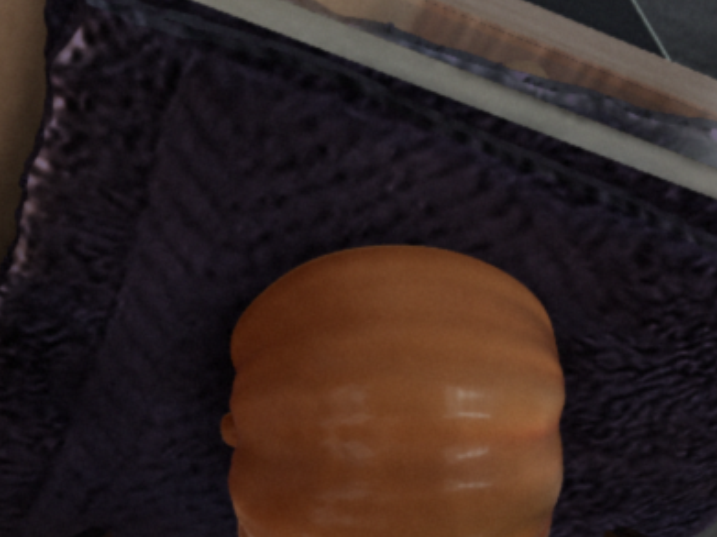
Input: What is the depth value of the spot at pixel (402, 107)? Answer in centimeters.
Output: 11.0 cm, roughly.
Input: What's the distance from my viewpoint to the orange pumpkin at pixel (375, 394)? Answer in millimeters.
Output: The depth is 111 mm.
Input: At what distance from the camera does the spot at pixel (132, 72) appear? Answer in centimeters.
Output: That's 10.4 cm.
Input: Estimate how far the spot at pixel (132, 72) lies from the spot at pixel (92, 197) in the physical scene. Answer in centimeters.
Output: 1.7 cm or so.
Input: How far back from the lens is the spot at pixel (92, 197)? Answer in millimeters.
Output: 114 mm, roughly.
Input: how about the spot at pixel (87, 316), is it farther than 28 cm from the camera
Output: No.
